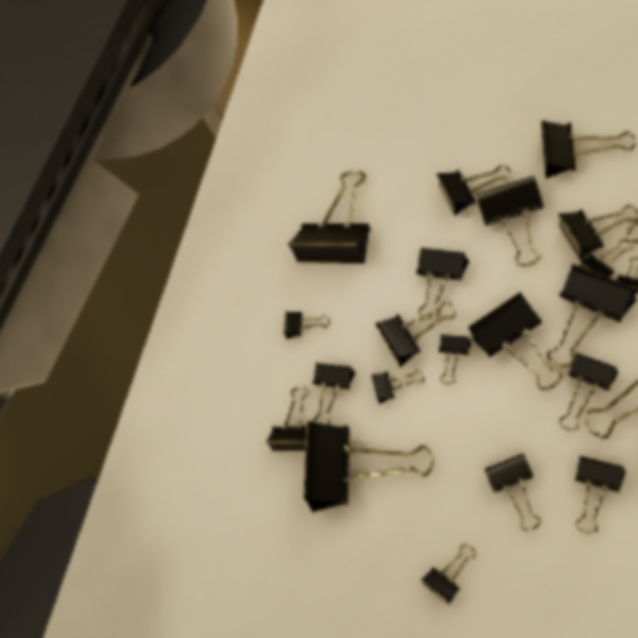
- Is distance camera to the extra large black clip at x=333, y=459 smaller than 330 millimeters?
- no
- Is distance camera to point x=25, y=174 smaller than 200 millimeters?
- no
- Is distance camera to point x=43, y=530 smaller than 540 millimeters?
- no
